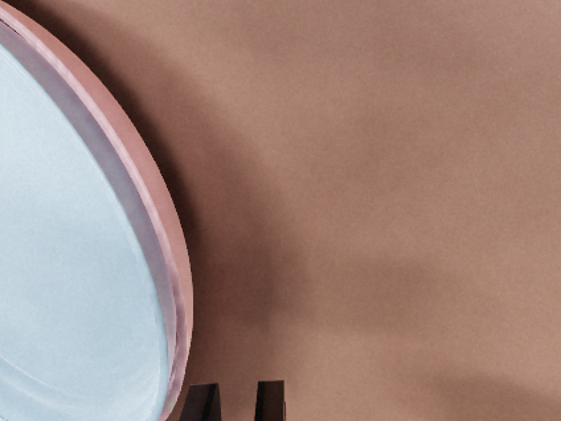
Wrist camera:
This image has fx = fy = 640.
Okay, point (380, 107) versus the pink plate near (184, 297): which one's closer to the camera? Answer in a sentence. It's point (380, 107).
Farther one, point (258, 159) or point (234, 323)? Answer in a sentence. Point (234, 323) is farther.
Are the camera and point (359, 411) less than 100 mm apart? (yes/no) No
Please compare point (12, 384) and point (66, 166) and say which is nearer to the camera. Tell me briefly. Point (66, 166), I think.
